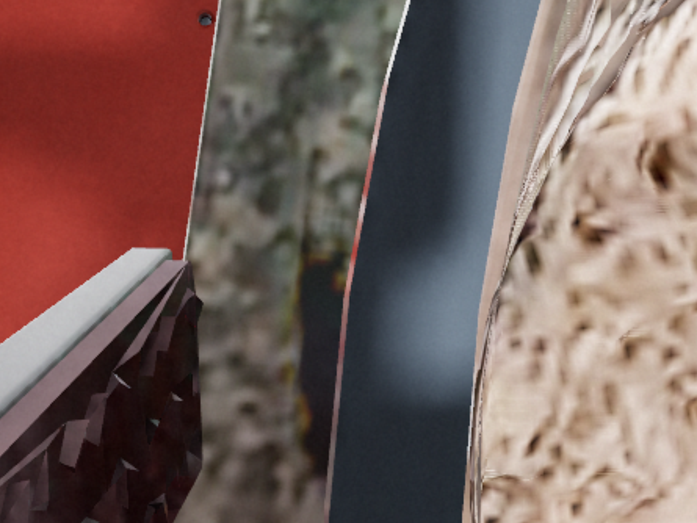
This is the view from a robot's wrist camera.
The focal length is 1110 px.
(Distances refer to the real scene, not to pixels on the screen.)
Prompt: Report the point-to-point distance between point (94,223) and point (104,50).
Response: I'd say 4.6in.

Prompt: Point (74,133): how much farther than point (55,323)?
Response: 26.6in more distance.

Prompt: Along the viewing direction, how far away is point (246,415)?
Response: Point (246,415) sits about 8.1in away.

